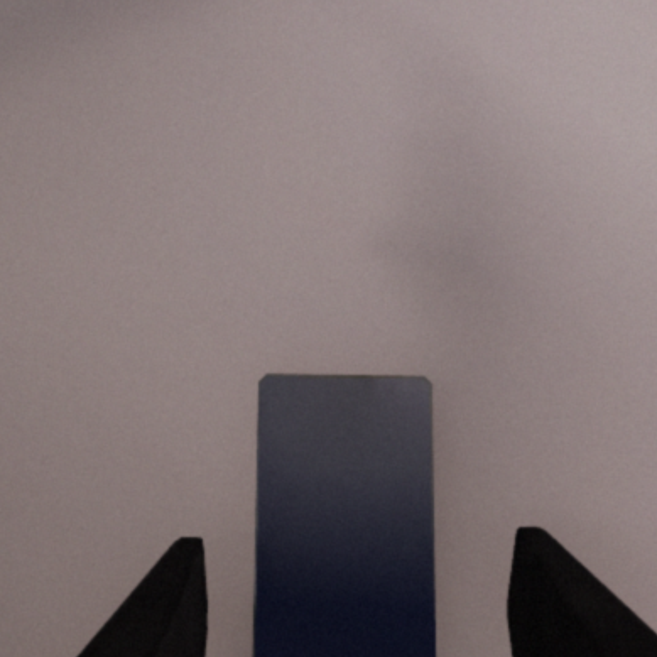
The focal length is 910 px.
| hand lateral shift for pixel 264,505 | left by 12 mm |
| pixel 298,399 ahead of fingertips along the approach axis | 12 mm |
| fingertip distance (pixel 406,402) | 22 mm |
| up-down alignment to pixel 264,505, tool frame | up by 5 mm |
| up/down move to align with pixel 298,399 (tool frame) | up by 17 mm |
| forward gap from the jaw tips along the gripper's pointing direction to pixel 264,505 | 6 mm |
